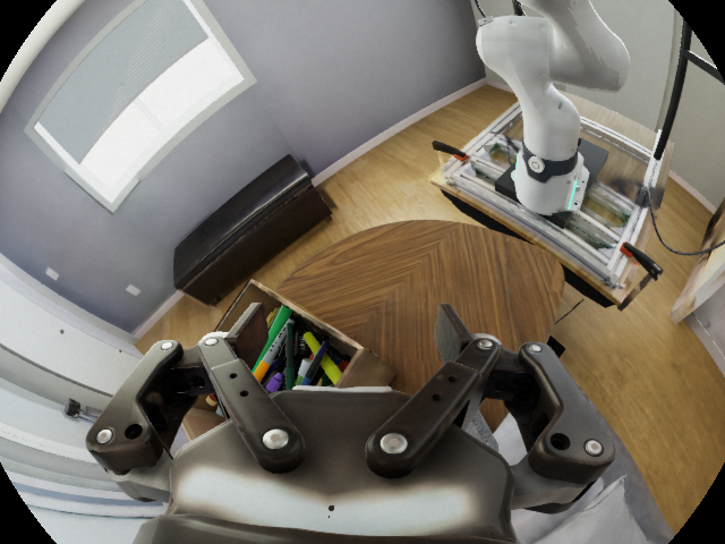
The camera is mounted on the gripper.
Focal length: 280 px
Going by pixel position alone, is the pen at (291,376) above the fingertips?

no

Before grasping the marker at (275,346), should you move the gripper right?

no

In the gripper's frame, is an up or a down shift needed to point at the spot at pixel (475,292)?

down

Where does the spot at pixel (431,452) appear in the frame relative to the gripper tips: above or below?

below

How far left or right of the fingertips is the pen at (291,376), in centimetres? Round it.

left 8 centimetres

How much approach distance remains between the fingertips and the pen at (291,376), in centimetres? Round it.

about 12 centimetres

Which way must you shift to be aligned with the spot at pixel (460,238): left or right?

right

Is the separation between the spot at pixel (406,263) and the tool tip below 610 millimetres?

yes

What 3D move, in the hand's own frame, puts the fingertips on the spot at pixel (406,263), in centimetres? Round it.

right 7 centimetres; down 5 centimetres; forward 25 centimetres

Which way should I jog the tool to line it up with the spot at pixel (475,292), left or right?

right

